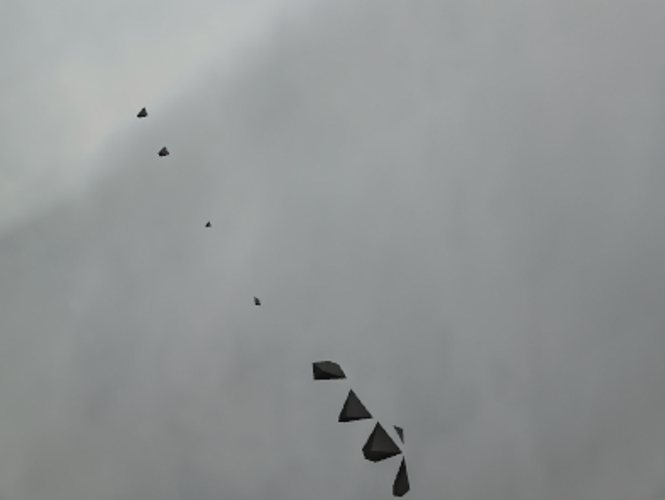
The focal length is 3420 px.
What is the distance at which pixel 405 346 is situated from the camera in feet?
3.03

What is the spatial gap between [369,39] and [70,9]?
82mm

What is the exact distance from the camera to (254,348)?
3.026ft

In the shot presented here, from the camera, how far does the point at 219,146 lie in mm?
932

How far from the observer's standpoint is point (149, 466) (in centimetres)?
91.6

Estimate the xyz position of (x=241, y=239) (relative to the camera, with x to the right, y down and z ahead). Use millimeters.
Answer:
(-25, -3, 927)

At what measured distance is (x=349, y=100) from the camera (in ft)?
3.06

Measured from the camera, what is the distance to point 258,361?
3.024 feet

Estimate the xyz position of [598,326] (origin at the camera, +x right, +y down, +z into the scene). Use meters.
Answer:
(0.072, 0.021, 0.923)

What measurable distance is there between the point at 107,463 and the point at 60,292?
48 millimetres

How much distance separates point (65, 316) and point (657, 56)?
176mm

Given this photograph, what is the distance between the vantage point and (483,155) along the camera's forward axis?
3.055ft

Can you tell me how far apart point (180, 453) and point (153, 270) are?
0.05 metres

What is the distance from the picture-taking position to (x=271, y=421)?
0.92 metres

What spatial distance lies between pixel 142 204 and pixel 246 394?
0.194ft

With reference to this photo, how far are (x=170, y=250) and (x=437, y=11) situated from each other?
99 millimetres

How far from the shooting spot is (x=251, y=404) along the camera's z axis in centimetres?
92.0

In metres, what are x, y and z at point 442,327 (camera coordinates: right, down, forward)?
(0.030, 0.021, 0.923)
